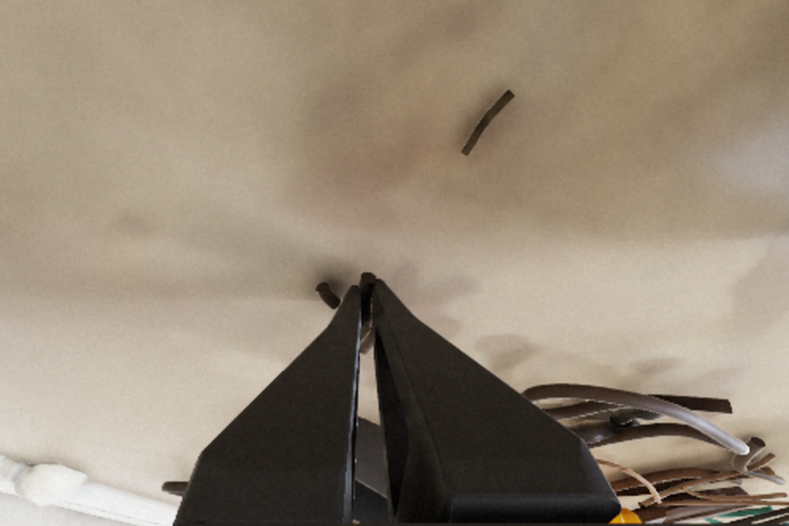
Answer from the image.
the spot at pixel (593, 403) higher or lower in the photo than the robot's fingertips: lower
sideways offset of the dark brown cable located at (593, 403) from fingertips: 12.1 centimeters right
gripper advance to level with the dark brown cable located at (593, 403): 0.8 centimeters
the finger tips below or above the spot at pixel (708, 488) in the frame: above
